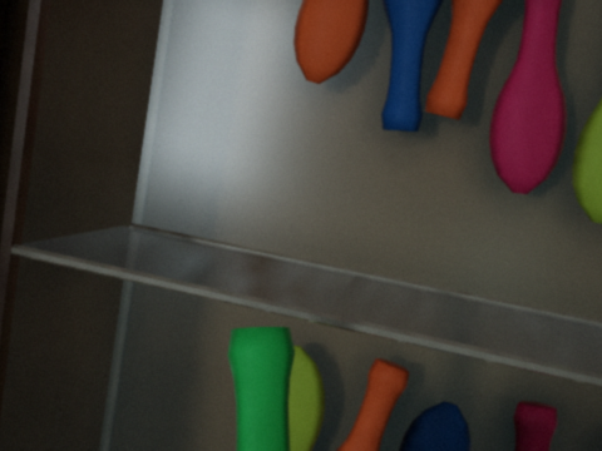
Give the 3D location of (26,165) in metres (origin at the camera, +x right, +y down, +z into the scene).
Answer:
(-0.049, -0.011, 0.120)

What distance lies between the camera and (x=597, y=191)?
5.52 inches

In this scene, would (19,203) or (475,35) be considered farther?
(475,35)

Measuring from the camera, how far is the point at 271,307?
111 mm

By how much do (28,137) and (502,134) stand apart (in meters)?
0.093

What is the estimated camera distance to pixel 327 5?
0.148m

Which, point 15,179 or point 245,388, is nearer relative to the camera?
point 245,388

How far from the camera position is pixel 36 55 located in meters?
0.117

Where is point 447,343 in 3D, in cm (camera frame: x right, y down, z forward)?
(2.3, 1.8, 10.6)

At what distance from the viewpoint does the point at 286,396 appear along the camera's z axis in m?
0.091

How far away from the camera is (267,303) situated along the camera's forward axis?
0.112 metres

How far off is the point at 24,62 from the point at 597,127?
0.362 ft

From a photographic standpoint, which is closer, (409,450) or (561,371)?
(561,371)

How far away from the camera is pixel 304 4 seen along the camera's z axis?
0.150 meters

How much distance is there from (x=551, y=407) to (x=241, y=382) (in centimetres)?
8.6

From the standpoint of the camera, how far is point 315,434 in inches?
6.23
